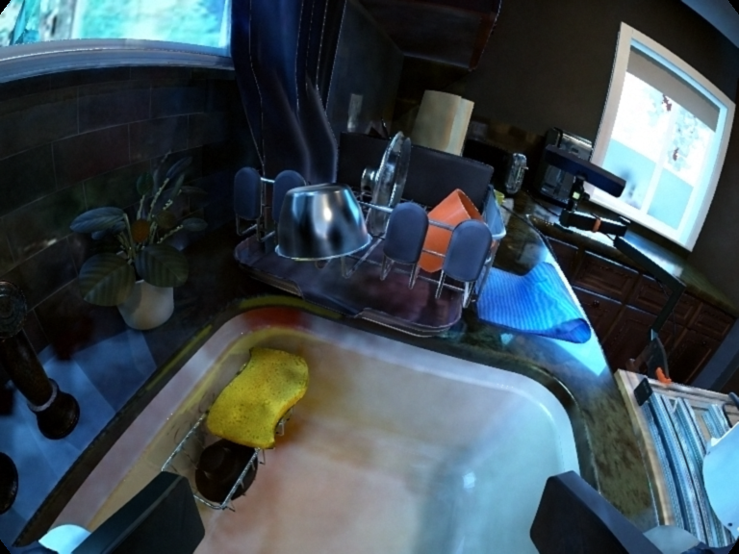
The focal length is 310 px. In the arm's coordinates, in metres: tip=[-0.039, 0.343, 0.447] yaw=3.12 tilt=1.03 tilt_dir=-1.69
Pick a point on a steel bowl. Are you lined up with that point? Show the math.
Steel bowl: at (330, 220)
Where the gripper would land, going straight down: below the picture
Offset right in the picture: about -0.029 m
Offset up in the picture: about 0.202 m
Picture right, in the arm's axes = (cos(yaw), sin(yaw)) = (cos(3.12), sin(3.12)) = (-1.000, 0.022)
Picture up, in the arm's axes = (-sin(yaw), cos(yaw)) = (-0.022, -1.000)
Move = offset right * picture right + offset up * picture up = -0.029 * (-1.000, 0.022) + 0.202 * (-0.022, -1.000) = (0.025, -0.203) m
New position = tip + move = (-0.039, 0.343) + (0.025, -0.203) = (-0.014, 0.140) m
Distance to move = sqrt(0.025^2 + (-0.203)^2) = 0.205 m
Lined up (within 0.02 m)? 0.205 >= 0.02, so no
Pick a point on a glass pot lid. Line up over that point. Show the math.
Glass pot lid: at (373, 178)
Where the gripper would land, going straight down: below the picture
Offset right in the picture: about 0.009 m
Offset up in the picture: about 0.388 m
Picture right, in the arm's axes = (cos(yaw), sin(yaw)) = (cos(3.12), sin(3.12)) = (-1.000, 0.022)
Picture up, in the arm's axes = (-sin(yaw), cos(yaw)) = (-0.022, -1.000)
Move = offset right * picture right + offset up * picture up = 0.009 * (-1.000, 0.022) + 0.388 * (-0.022, -1.000) = (-0.018, -0.388) m
New position = tip + move = (-0.039, 0.343) + (-0.018, -0.388) = (-0.057, -0.045) m
Distance to move = sqrt((-0.018)^2 + (-0.388)^2) = 0.388 m
Lined up before the move (within 0.02 m)? 0.388 >= 0.02, so no
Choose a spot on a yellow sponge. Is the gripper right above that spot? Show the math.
Yellow sponge: at (245, 408)
Where the gripper would land, going straight down: below the picture
Offset right in the picture: about -0.093 m
Offset up in the picture: about 0.140 m
Picture right, in the arm's axes = (cos(yaw), sin(yaw)) = (cos(3.12), sin(3.12)) = (-1.000, 0.022)
Picture up, in the arm's axes = (-sin(yaw), cos(yaw)) = (-0.022, -1.000)
Move = offset right * picture right + offset up * picture up = -0.093 * (-1.000, 0.022) + 0.140 * (-0.022, -1.000) = (0.090, -0.142) m
New position = tip + move = (-0.039, 0.343) + (0.090, -0.142) = (0.051, 0.201) m
Distance to move = sqrt(0.090^2 + (-0.142)^2) = 0.168 m
Lined up (within 0.02 m)? 0.168 >= 0.02, so no
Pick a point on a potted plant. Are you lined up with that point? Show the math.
Potted plant: at (103, 276)
Where the gripper would land, going straight down: below the picture
Offset right in the picture: about -0.204 m
Offset up in the picture: about 0.128 m
Picture right, in the arm's axes = (cos(yaw), sin(yaw)) = (cos(3.12), sin(3.12)) = (-1.000, 0.022)
Picture up, in the arm's axes = (-sin(yaw), cos(yaw)) = (-0.022, -1.000)
Move = offset right * picture right + offset up * picture up = -0.204 * (-1.000, 0.022) + 0.128 * (-0.022, -1.000) = (0.201, -0.132) m
New position = tip + move = (-0.039, 0.343) + (0.201, -0.132) = (0.162, 0.211) m
Distance to move = sqrt(0.201^2 + (-0.132)^2) = 0.240 m
Lined up (within 0.02 m)? 0.240 >= 0.02, so no
